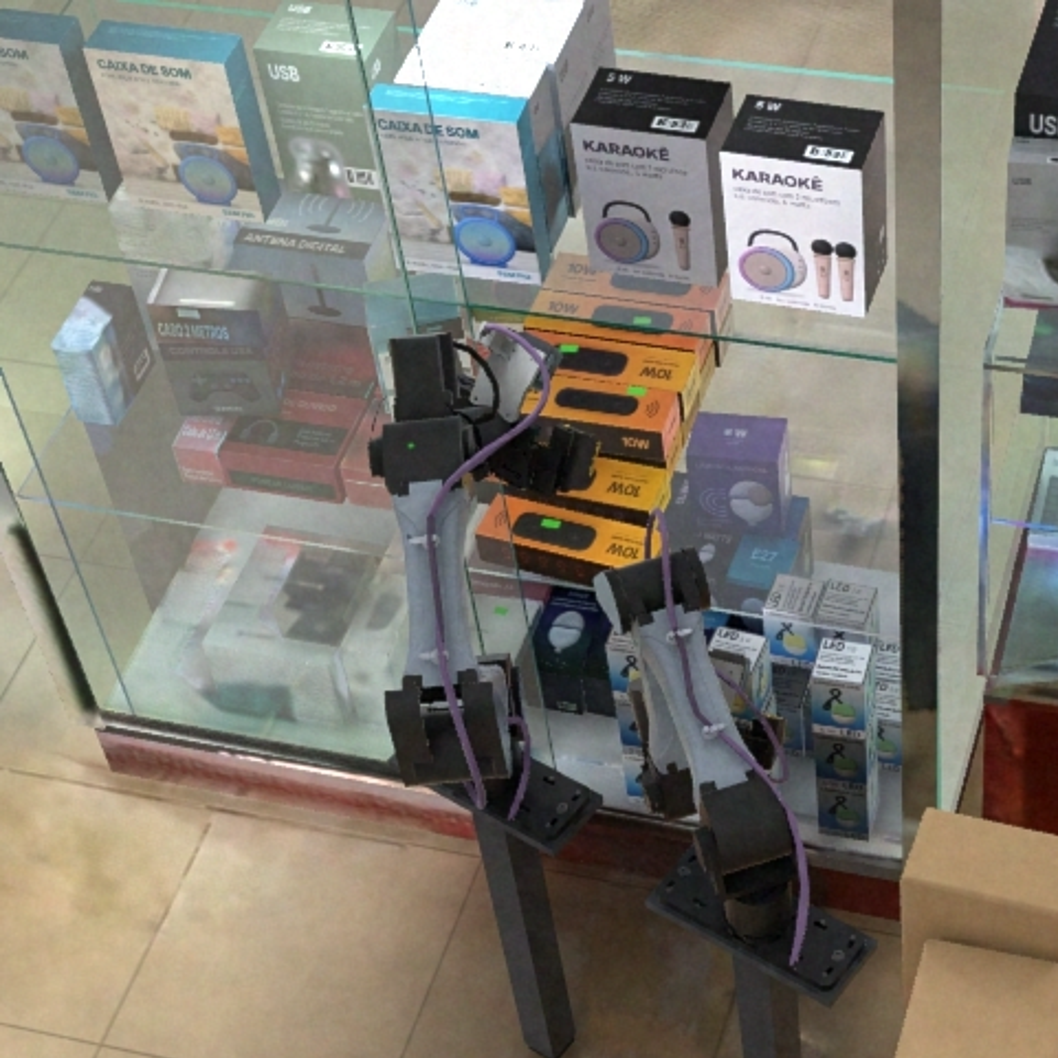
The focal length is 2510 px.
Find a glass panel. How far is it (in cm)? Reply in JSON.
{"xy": [434, 249], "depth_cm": 232.5}
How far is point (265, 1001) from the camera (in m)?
2.93
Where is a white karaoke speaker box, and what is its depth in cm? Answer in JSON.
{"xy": [784, 218], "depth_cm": 226.7}
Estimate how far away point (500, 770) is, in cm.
213.4
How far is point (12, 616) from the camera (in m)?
3.35
